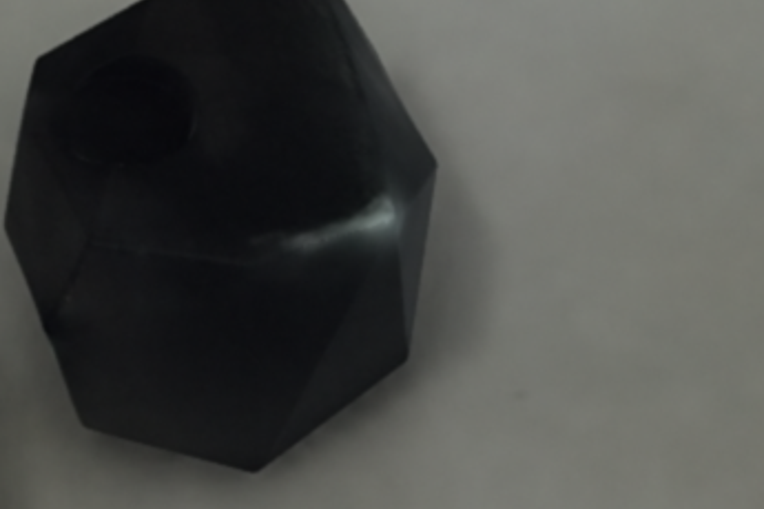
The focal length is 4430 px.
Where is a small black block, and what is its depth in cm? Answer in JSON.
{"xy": [233, 304], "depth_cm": 66.5}
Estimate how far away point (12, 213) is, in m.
0.683
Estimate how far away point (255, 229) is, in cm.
66.3
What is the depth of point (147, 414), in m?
0.683
